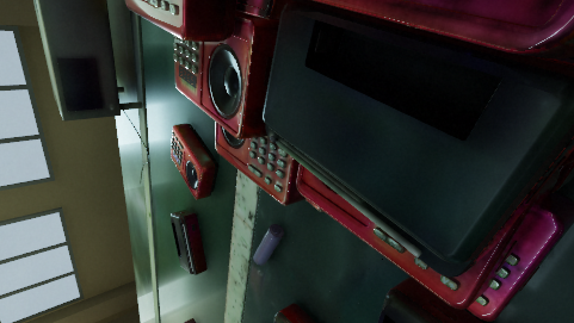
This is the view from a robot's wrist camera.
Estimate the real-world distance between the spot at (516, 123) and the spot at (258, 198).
31.0 cm

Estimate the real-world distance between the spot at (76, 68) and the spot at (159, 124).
18.5 cm

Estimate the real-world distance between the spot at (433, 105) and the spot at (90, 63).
66.8 cm

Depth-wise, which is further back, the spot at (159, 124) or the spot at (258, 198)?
the spot at (159, 124)

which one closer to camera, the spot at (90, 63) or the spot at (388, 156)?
the spot at (388, 156)

